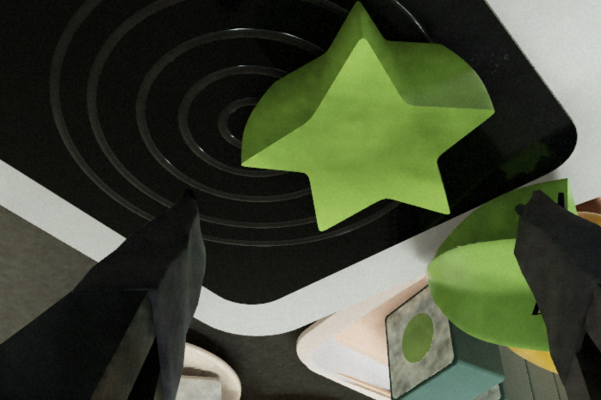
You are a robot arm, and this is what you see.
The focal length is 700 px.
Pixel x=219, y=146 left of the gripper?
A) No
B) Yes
B)

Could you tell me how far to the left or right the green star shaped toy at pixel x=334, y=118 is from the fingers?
left by 0.4 centimeters

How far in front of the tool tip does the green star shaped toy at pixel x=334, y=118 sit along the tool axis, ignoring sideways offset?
0.9 centimeters

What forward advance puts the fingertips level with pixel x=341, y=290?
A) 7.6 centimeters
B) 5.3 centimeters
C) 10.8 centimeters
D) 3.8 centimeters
D)

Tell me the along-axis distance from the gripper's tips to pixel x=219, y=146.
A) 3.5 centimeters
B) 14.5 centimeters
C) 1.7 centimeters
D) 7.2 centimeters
A)

